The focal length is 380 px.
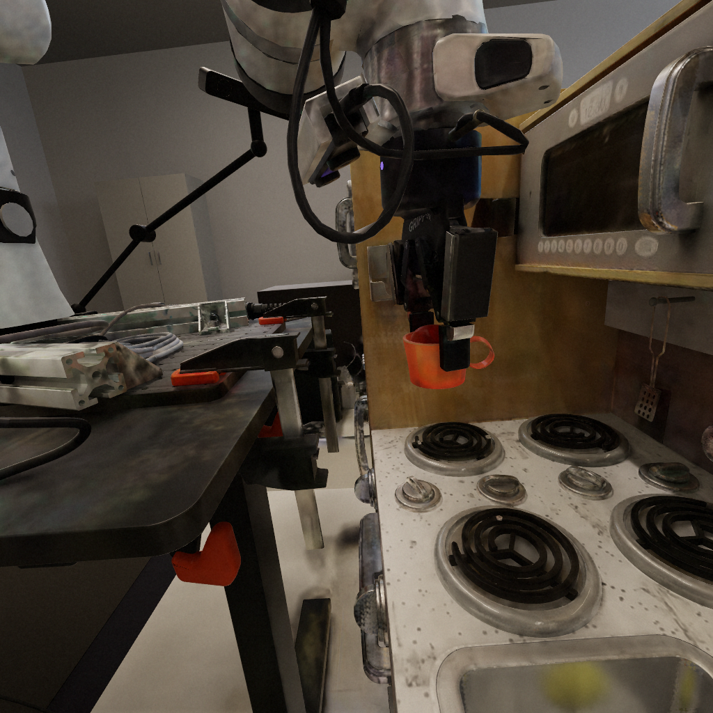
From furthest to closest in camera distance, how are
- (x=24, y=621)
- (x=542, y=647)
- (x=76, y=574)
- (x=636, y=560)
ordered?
(x=76, y=574)
(x=24, y=621)
(x=636, y=560)
(x=542, y=647)

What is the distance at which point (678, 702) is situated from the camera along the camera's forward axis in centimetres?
25.3

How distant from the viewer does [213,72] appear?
54.8 cm

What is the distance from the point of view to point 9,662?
856 millimetres

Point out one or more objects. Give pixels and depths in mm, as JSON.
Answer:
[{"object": "orange-red cup", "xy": [426, 373], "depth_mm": 306}, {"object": "hanging utensil", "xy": [654, 406], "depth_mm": 430}, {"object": "oven knob", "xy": [370, 607], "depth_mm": 355}, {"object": "stove knob", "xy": [590, 482], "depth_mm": 415}]

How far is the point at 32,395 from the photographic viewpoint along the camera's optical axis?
0.894 ft

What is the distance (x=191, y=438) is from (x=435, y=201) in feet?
0.732

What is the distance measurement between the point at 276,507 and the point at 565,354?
3.603ft

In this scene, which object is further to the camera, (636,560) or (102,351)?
(636,560)

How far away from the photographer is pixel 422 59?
230mm

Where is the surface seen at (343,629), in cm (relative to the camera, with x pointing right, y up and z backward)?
(-3.0, -63.4, -87.1)

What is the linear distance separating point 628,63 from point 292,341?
0.348 meters

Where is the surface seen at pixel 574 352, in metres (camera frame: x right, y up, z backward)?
(0.333, 0.006, -0.573)

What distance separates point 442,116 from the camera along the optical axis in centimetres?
24.8

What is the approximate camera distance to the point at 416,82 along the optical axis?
0.234 m

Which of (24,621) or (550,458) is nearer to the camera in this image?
(550,458)

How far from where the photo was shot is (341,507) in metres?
1.293

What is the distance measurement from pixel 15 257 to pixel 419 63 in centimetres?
43.9
